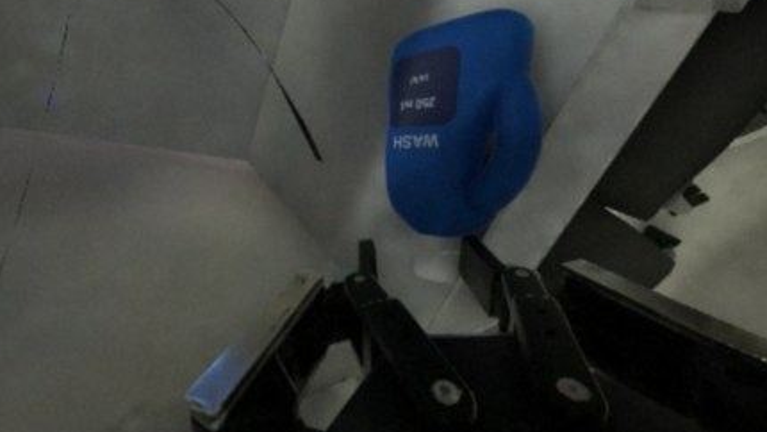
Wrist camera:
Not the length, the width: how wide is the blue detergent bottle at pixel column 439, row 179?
approximately 71 mm
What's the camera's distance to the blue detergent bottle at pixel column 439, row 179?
approximately 156 mm
